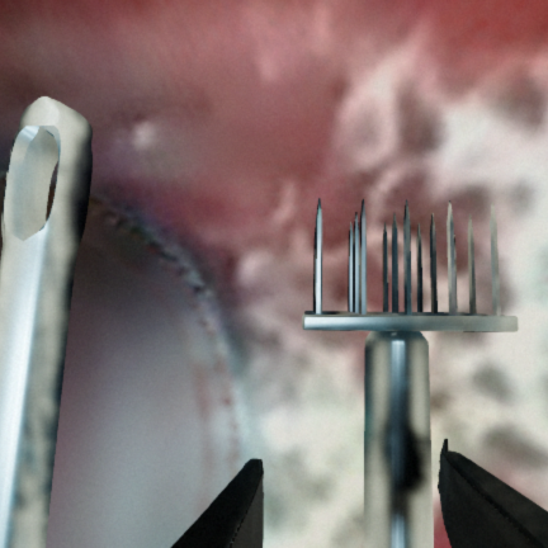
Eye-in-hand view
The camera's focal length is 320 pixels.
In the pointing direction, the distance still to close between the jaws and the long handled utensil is 1.0 centimeters.
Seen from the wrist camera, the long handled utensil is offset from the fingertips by 8.4 centimeters left.
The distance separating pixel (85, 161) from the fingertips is 12.4 centimeters.
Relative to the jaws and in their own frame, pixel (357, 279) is 0.3 centimeters right, 4.5 centimeters up and 2.3 centimeters forward.
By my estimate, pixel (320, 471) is 10.2 centimeters from the camera.
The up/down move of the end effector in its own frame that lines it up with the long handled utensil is 2.3 centimeters up.
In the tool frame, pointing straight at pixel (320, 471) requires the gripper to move down.
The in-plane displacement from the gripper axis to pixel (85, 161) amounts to 8.5 centimeters left and 8.0 centimeters up.
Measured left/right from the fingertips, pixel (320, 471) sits 0.8 centimeters left.
